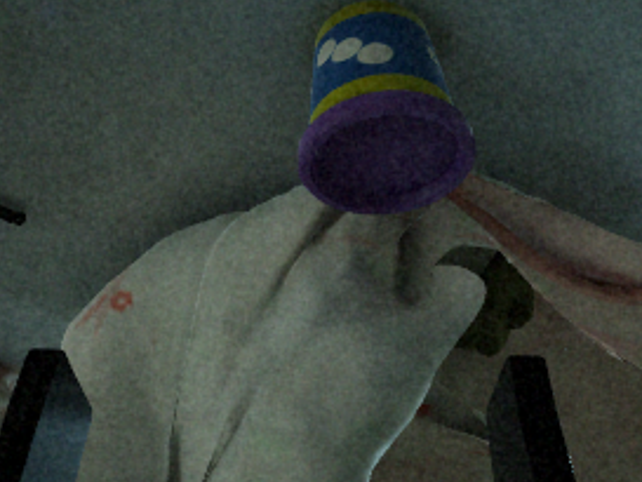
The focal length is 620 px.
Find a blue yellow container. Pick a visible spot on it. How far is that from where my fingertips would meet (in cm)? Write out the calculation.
Where the fingertips would meet: pixel (283, 340), depth: about 11.9 cm
Blue yellow container: pixel (403, 59), depth: about 16.8 cm
Ahead = object depth - fingertip depth = 16.8 - 11.9 = 4.9 cm
Right of the fingertips: about 3.0 cm
Down from the fingertips: about -7.0 cm
Straight-line distance = sqrt(ahead^2 + right^2 + down^2) = sqrt(4.9^2 + 3.0^2 + (-7.0)^2) = 9.1 cm
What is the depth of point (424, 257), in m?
0.223
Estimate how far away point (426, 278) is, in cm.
21.6
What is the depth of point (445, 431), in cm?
26.9
